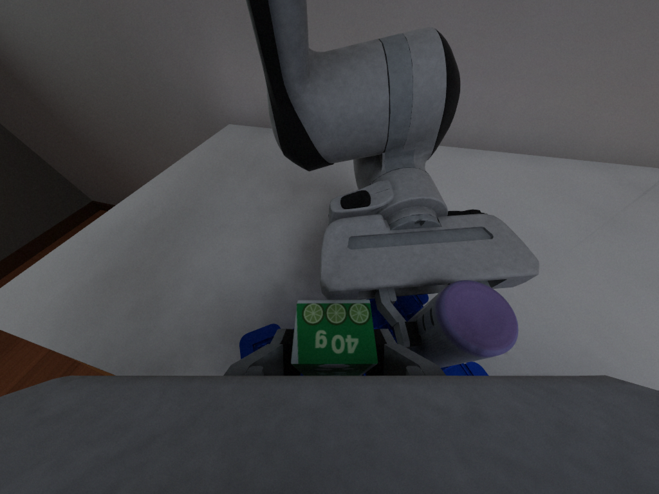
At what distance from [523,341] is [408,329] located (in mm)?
264

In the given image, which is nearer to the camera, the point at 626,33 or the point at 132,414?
the point at 132,414

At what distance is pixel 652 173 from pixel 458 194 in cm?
55.6

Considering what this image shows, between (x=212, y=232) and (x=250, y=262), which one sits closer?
(x=250, y=262)

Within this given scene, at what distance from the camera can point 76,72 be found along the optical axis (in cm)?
78.8

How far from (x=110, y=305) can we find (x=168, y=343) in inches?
5.57

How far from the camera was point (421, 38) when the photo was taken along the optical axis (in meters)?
0.159

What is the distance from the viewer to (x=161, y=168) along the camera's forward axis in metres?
1.094

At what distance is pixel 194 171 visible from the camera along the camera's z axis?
58.1 centimetres

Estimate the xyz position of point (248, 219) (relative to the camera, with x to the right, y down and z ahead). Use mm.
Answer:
(-186, -62, 453)

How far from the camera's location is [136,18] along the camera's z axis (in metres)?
0.604

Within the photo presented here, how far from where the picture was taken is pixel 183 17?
22.50 inches

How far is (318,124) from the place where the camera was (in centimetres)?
17.6

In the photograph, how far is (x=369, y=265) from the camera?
0.181m

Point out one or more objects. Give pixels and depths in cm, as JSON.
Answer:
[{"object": "purple cylinder", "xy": [450, 334], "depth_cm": 12.1}, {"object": "long box", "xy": [349, 348], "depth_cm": 8.1}]

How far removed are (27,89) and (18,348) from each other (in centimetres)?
125.9

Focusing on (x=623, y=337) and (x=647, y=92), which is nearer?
(x=623, y=337)

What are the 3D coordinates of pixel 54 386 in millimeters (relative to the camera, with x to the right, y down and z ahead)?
(-84, 42, 60)
